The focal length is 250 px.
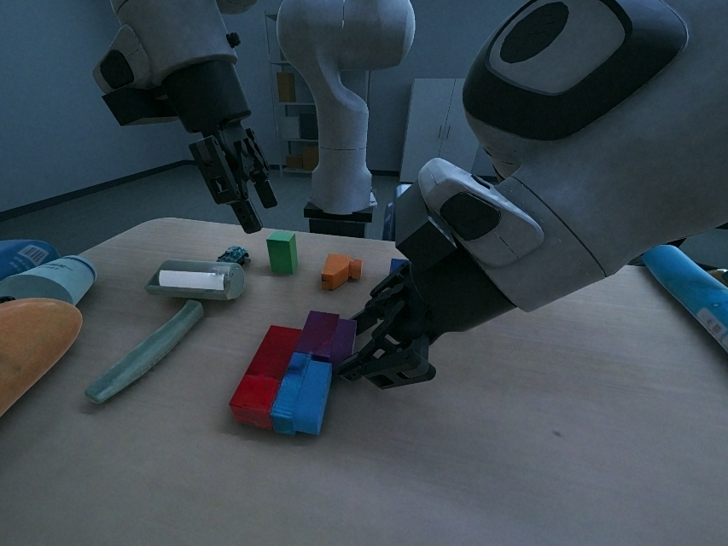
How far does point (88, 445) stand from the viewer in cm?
18.9

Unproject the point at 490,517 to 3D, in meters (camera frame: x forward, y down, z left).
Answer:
(0.193, 0.175, -0.088)

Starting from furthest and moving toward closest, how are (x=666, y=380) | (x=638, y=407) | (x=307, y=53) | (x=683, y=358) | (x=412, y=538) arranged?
(x=307, y=53) → (x=683, y=358) → (x=666, y=380) → (x=638, y=407) → (x=412, y=538)

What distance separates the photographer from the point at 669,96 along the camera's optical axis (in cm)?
13.3

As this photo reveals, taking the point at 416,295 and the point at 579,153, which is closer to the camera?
the point at 579,153

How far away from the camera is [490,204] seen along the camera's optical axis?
0.504ft

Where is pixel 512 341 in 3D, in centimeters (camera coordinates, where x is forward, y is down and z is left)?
(33.8, 8.5, -17.9)

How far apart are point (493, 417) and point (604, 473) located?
80 millimetres

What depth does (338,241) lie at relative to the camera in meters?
0.53

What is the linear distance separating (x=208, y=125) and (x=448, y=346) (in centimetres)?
35.8

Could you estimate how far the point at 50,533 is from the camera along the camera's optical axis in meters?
0.15

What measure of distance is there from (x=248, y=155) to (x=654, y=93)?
12.96 inches

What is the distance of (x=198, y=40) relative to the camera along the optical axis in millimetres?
205

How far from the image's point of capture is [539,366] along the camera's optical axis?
310 mm

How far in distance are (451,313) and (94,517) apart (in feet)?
0.96

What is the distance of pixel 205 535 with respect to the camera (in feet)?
0.53

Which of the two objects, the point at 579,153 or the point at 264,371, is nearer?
the point at 579,153

